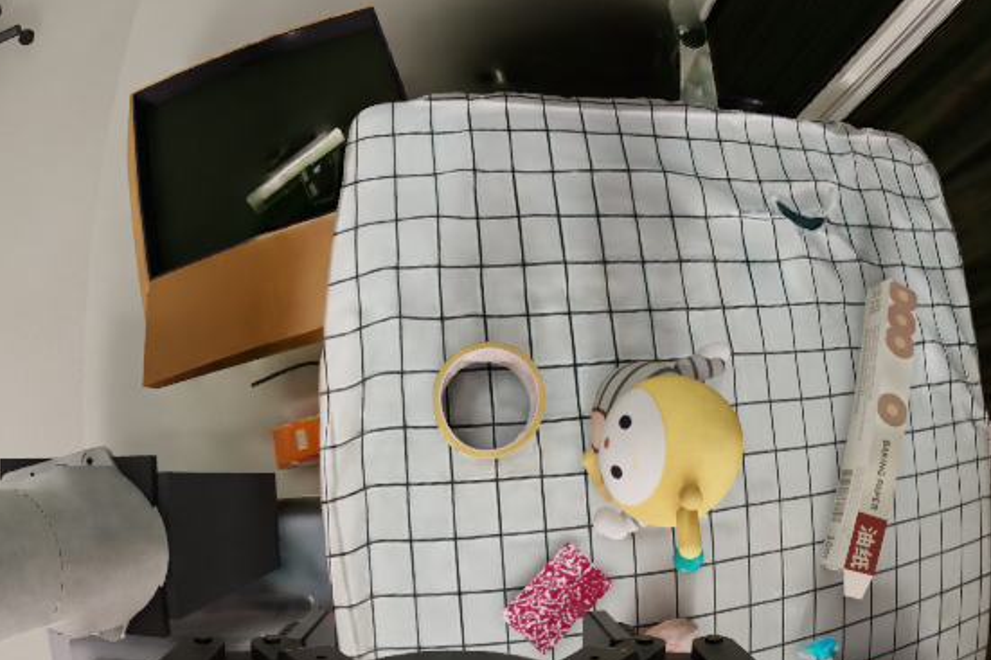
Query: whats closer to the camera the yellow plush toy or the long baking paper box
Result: yellow plush toy
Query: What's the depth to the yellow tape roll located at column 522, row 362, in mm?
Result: 443
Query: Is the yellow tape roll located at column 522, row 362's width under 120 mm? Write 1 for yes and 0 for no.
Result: 1
